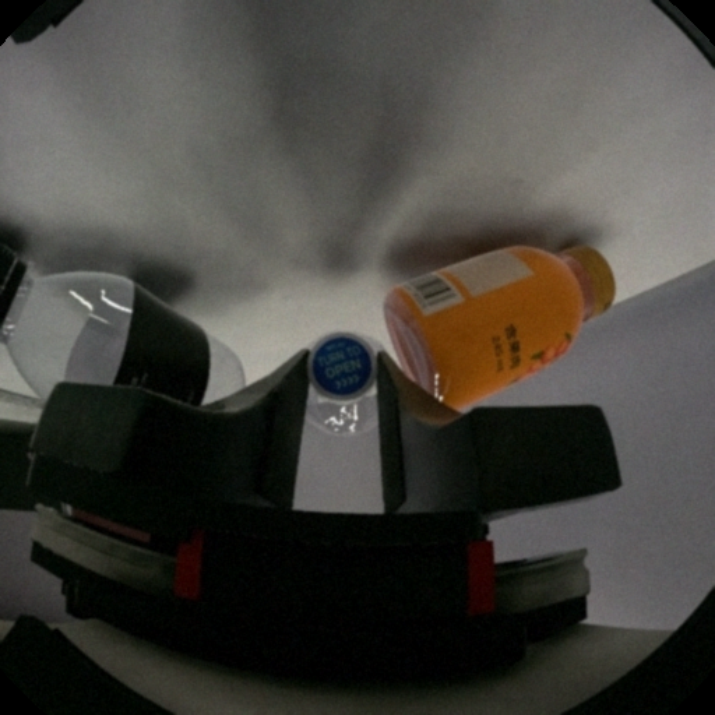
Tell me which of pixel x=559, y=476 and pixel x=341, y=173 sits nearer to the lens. pixel x=559, y=476
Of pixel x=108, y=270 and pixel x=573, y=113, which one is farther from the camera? pixel x=108, y=270
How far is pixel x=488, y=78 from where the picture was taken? 2.1 in
